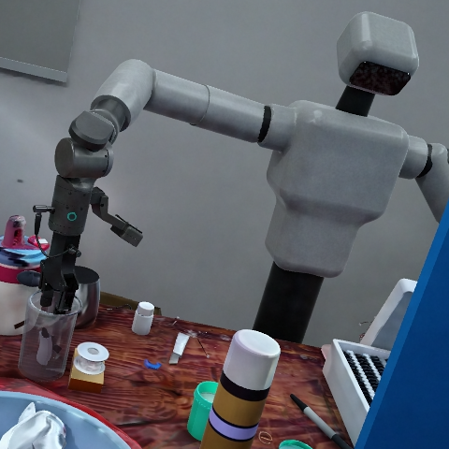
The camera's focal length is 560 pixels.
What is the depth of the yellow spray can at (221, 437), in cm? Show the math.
Real span ≈ 6.4 cm
Opposite edges: (204, 432), (250, 447)
Apparent span = sqrt((250 - 204)^2 + (447 - 432)^2) = 48 px
Depth = focal length * real span / apparent span = 560 * 6.4 / 48 = 74.7 cm
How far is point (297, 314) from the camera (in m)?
1.359
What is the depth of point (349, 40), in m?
1.173
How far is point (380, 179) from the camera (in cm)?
122.9
